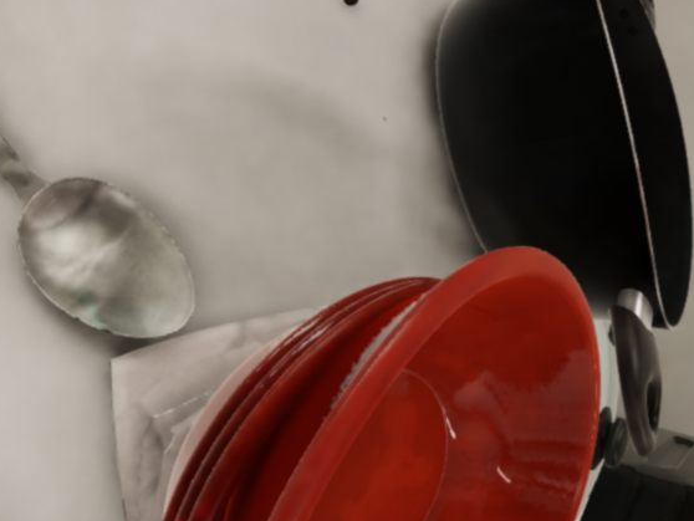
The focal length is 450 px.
### Estimate depth: point column 587, row 345. Measure in millimeters. Return JSON.
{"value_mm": 138}

### How far from the camera would you say the black pot at column 577, row 14 is? Measure in millimeters. Return JSON.
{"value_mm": 161}

### Tell me how far into the scene point column 65, row 223 sits, measured from the camera. Measure in millimeters. Return JSON.
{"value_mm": 120}

### I'd like the distance from the camera to point column 40, row 419. Measure in millimeters. Return JSON.
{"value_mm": 110}

